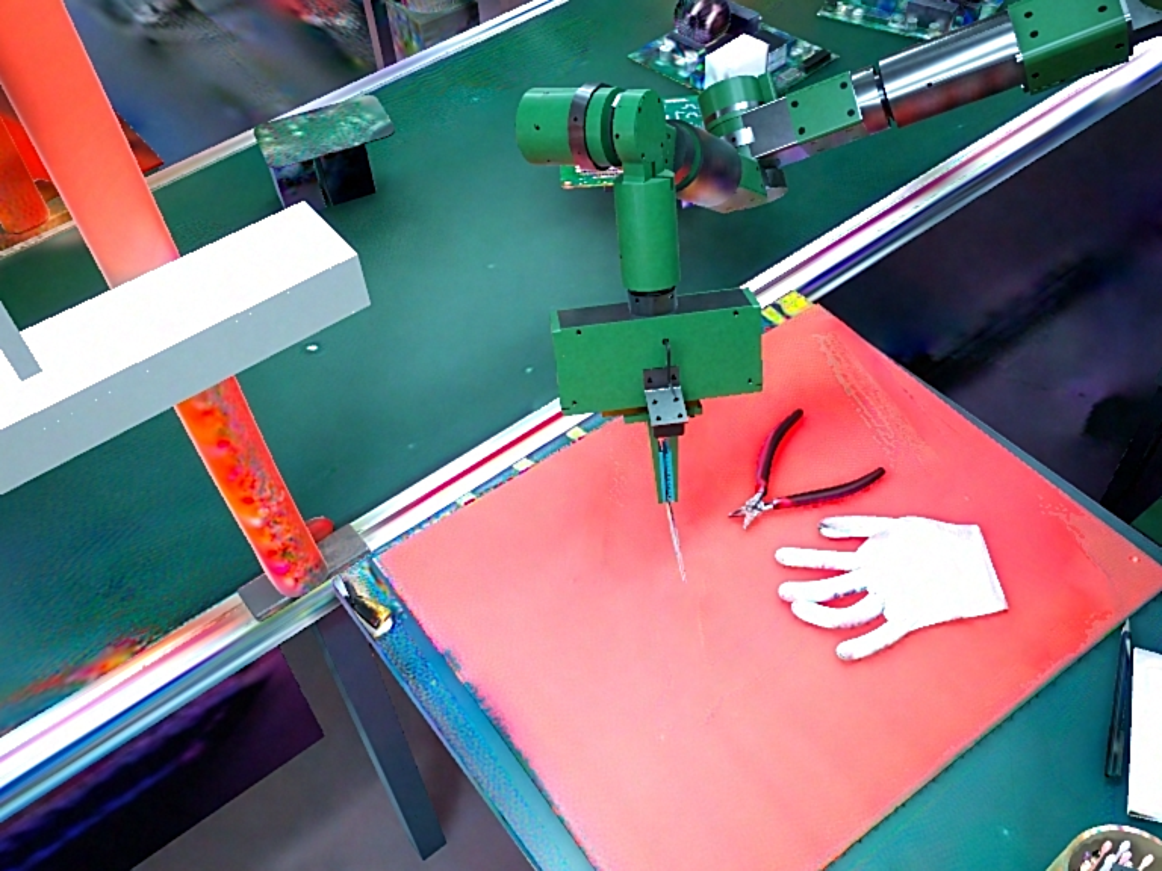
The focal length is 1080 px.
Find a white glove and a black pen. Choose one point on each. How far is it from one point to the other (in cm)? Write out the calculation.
White glove: at (902, 569), depth ≈ 89.8 cm
Black pen: at (1118, 693), depth ≈ 82.2 cm
Difference across the image ≈ 16.5 cm
Depth difference = 89.8 - 82.2 = 7.6 cm
Distance = √(difference across the image² + depth difference²) = √(16.5² + 7.6²) = 18.2 cm
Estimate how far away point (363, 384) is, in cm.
109.2
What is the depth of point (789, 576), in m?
0.912
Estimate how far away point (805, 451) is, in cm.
100.0
